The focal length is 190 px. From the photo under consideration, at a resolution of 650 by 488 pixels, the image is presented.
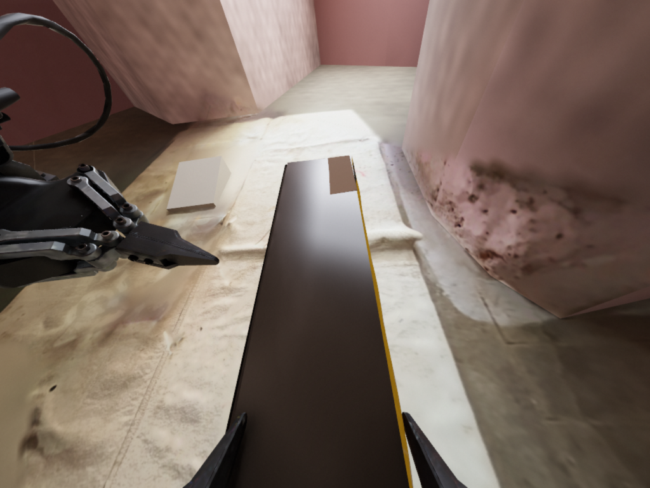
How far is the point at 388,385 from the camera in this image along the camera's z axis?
0.333ft

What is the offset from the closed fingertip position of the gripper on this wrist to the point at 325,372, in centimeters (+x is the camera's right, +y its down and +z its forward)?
(0.0, -1.3, 0.7)

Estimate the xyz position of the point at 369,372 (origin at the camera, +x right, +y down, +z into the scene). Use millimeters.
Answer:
(24, 71, 106)

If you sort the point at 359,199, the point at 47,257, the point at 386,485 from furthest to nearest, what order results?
1. the point at 359,199
2. the point at 47,257
3. the point at 386,485

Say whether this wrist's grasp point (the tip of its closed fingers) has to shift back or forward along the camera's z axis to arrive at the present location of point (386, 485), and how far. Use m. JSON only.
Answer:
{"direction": "back", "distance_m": 0.019}

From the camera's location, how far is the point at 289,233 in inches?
6.91

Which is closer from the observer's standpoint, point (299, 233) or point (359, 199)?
point (299, 233)

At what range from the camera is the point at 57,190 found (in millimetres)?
137

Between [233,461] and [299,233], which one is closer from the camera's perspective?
[233,461]

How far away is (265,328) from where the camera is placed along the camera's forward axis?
12.6 centimetres

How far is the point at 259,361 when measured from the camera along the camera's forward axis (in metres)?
0.115

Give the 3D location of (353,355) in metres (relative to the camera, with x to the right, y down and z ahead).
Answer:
(0.017, 0.065, 0.111)

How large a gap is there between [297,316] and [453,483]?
0.095 m

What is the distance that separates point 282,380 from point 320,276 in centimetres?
6.8

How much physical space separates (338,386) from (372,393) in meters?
0.018

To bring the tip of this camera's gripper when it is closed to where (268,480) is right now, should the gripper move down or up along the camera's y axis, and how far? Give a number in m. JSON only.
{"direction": "down", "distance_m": 0.020}

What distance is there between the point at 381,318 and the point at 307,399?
0.205ft

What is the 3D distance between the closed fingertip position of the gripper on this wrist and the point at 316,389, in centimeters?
0.8

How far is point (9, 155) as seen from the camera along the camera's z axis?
0.115 m

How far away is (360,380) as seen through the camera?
10.4 cm

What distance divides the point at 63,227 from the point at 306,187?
183mm

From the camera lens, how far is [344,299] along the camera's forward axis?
0.434 feet

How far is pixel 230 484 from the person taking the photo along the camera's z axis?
8.6cm

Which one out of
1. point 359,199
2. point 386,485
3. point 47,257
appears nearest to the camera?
point 386,485

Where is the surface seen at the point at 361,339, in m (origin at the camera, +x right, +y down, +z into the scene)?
(0.022, 0.058, 0.116)

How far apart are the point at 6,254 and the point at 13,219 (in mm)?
33

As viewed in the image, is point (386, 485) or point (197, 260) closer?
point (386, 485)
